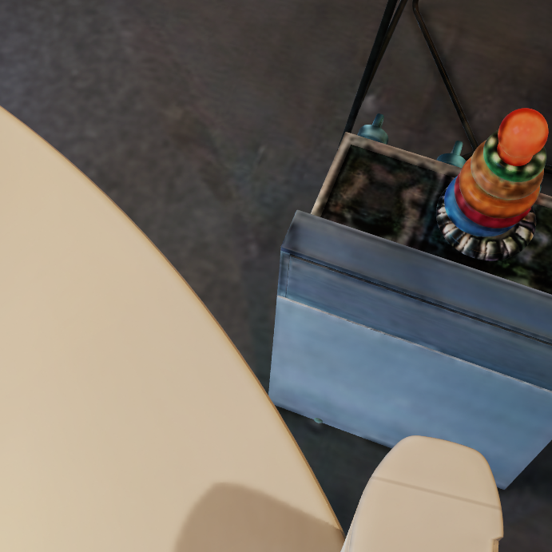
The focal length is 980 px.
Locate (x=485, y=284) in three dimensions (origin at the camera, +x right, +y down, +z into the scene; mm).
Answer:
(216, 9, 1020)

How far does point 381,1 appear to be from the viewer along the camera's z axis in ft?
5.968

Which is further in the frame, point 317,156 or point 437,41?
point 437,41

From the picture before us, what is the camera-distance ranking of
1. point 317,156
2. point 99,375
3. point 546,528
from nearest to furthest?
point 99,375
point 546,528
point 317,156

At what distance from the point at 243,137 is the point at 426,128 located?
12.32 inches

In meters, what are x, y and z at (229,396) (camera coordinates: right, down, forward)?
(-0.016, 0.041, 0.332)

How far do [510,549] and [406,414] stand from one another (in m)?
0.262

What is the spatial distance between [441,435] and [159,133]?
28.19 inches

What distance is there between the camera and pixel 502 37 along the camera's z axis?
70.40 inches

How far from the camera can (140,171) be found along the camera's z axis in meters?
1.632

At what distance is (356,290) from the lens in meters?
1.056

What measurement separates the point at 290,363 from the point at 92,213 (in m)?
0.939

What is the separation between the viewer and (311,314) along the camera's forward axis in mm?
1141

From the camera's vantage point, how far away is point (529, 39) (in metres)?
1.788

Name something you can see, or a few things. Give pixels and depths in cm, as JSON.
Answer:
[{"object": "ring stacker", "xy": [482, 229], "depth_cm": 111.1}, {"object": "chair", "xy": [388, 32], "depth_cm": 141.5}]

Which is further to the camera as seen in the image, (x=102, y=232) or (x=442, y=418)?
(x=442, y=418)

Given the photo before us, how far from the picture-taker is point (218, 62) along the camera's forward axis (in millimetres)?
1743

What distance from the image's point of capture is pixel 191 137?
1.667 m
